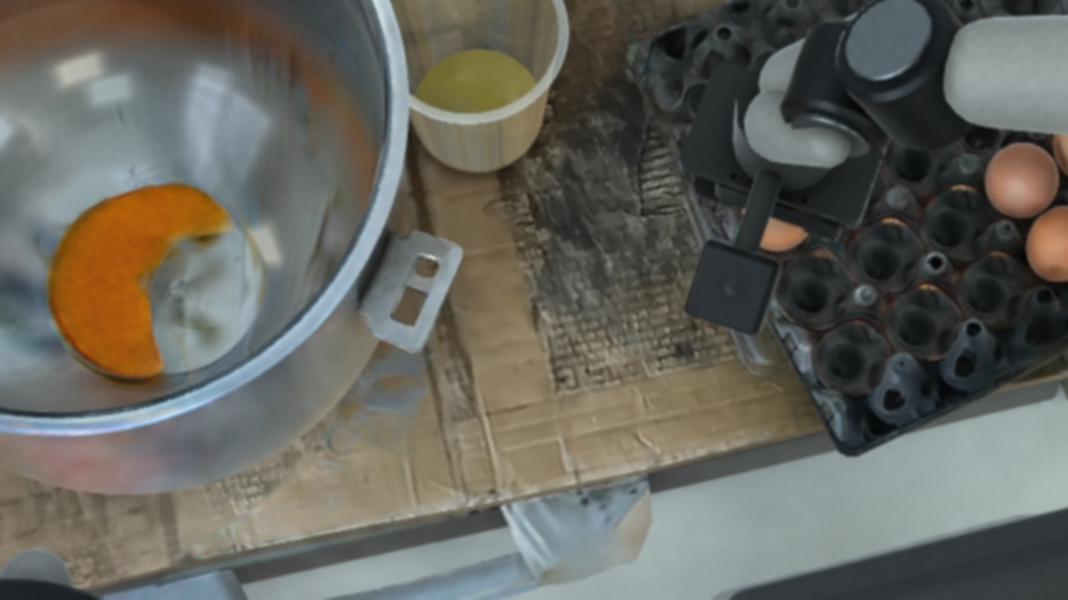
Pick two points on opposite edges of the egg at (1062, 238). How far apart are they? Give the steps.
Physical size ≈ 4.3 cm
Endpoints: (1062, 207), (1062, 281)
Apparent size = 281 - 207 = 74 px
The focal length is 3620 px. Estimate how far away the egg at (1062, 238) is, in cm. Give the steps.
Distance from the camera = focal length · physical size / apparent size = 3620 · 4.3 / 74 = 210.4 cm
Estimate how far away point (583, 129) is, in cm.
212.4
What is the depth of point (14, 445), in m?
1.851
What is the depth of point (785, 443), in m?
2.072
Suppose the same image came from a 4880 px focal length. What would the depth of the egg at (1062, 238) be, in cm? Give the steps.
Distance from the camera = focal length · physical size / apparent size = 4880 · 4.3 / 74 = 283.6 cm
